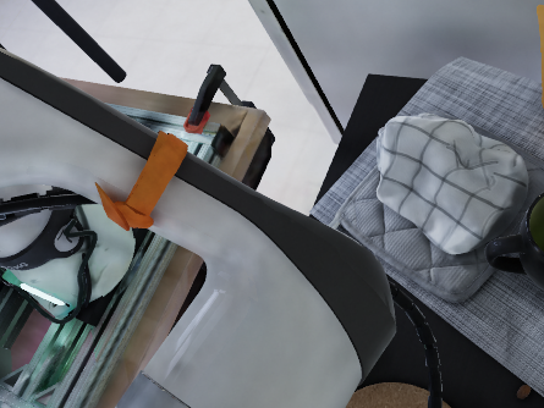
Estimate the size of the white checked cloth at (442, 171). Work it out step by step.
Real size ~ 18.4 cm
Edges: (385, 125), (509, 225)
Size in pixels = sqrt((509 - 385)**2 + (225 - 125)**2) = 159 px
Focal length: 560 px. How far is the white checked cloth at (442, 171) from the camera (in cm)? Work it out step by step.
Distance from the camera = focal length * real size / size in pixels = 560 * 18.4 / 159 = 64.8 cm
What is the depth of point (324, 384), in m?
0.26
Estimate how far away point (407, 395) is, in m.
0.61
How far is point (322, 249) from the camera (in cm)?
26.3
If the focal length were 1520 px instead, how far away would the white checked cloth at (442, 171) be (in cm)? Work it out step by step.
Distance from the camera = focal length * real size / size in pixels = 1520 * 18.4 / 159 = 175.9 cm
